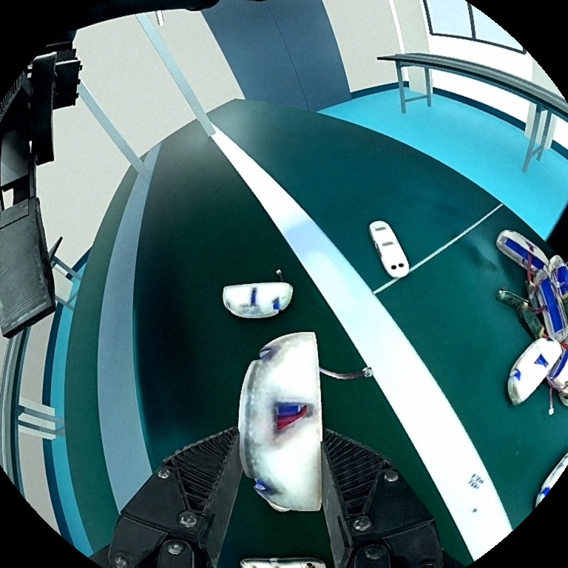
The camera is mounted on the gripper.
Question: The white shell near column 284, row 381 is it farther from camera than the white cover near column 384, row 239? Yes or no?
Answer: no

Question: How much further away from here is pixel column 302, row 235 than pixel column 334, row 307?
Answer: The additional distance from the camera to pixel column 302, row 235, beyond pixel column 334, row 307, is 7.8 centimetres.

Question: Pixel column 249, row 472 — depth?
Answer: Pixel column 249, row 472 is at a depth of 7.9 centimetres.

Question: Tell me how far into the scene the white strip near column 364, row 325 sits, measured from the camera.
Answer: In camera coordinates, the white strip near column 364, row 325 has a depth of 24.7 centimetres.

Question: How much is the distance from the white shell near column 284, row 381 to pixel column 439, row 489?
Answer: In the real scene, the white shell near column 284, row 381 and pixel column 439, row 489 are separated by 21.7 centimetres, point to point.

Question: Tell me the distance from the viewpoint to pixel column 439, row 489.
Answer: The estimated depth of pixel column 439, row 489 from the camera is 12.4 centimetres.

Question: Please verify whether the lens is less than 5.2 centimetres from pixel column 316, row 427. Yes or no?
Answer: no

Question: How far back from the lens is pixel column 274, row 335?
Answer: Measured from the camera, pixel column 274, row 335 is 27.6 centimetres away.

